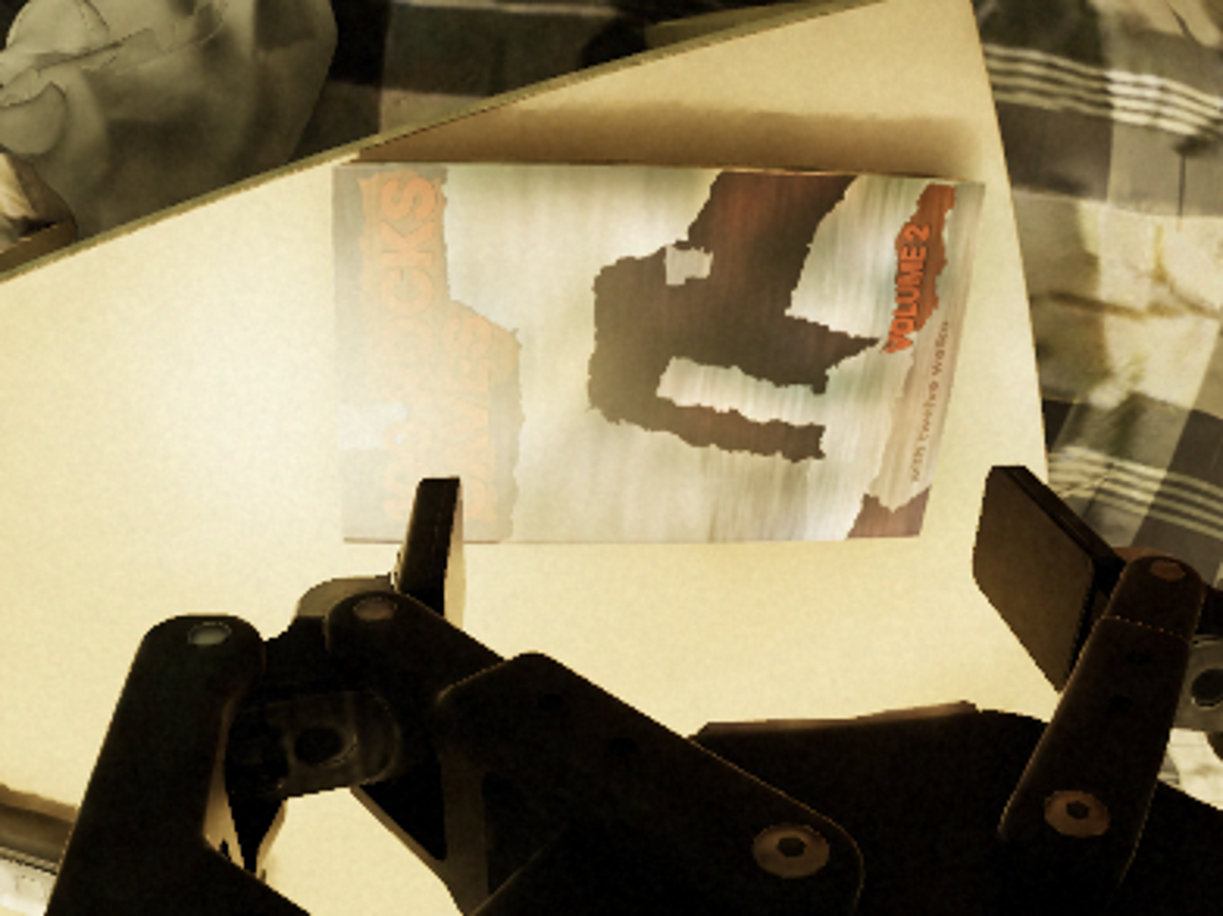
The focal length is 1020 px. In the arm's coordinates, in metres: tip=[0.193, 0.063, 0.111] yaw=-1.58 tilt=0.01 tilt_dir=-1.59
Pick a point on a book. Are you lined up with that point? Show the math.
Book: at (470, 298)
Going straight down, the gripper lands at: (654, 328)
Offset right in the image ~ -0.048 m
Offset up in the image ~ 0.009 m
Image right, in the arm's axes = (cos(yaw), sin(yaw)) = (cos(-1.58), sin(-1.58)) = (-0.009, -1.000)
Image up, in the arm's axes = (-sin(yaw), cos(yaw)) = (1.000, -0.009)
Move = offset right * image right + offset up * image up = -0.048 * (-0.009, -1.000) + 0.009 * (1.000, -0.009) = (0.009, 0.048) m
New position = tip + move = (0.193, 0.063) + (0.009, 0.048) = (0.202, 0.111) m
Length of the move = sqrt(0.009**2 + 0.048**2) = 0.049 m
Lined up (within 0.02 m)? 0.049 >= 0.02, so no
